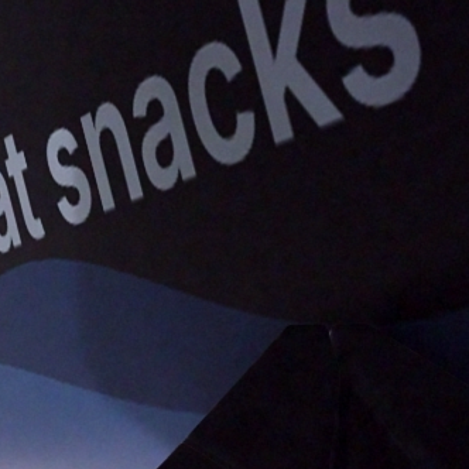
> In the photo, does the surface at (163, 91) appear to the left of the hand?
Yes.
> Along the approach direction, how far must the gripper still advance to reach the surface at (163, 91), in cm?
3.0 centimetres.
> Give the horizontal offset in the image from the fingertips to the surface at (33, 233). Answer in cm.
Left 4.2 centimetres.
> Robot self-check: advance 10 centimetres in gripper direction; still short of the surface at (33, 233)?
No.
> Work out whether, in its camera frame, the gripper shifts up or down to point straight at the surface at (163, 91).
Up.
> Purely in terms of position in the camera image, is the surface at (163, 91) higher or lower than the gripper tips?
Higher.
